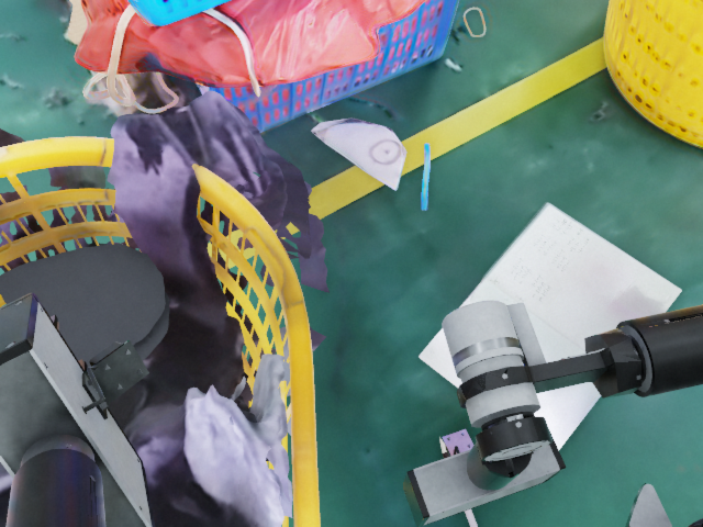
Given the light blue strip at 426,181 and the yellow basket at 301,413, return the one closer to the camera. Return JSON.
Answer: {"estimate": "yellow basket"}
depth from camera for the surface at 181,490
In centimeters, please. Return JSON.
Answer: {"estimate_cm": 64}
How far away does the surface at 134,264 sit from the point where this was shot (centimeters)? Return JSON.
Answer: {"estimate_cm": 76}
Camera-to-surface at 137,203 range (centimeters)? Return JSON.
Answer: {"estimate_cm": 70}
